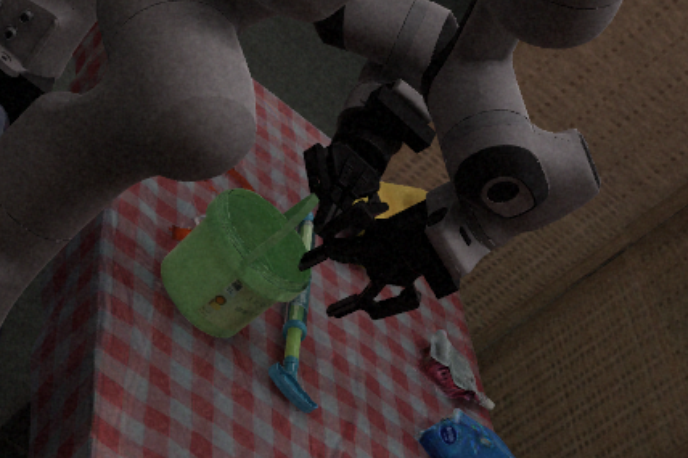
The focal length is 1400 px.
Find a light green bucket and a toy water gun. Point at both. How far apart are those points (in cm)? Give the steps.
Light green bucket: pixel (222, 275), depth ≈ 157.5 cm
Toy water gun: pixel (294, 338), depth ≈ 171.4 cm
Gap across the image ≈ 12.7 cm
Depth gap = 171.4 − 157.5 = 13.9 cm
Total distance = √(gap across the image² + depth gap²) = √(12.7² + 13.9²) = 18.8 cm
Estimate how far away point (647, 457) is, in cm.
211.3
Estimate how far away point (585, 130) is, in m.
2.313
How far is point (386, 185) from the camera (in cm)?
223.3
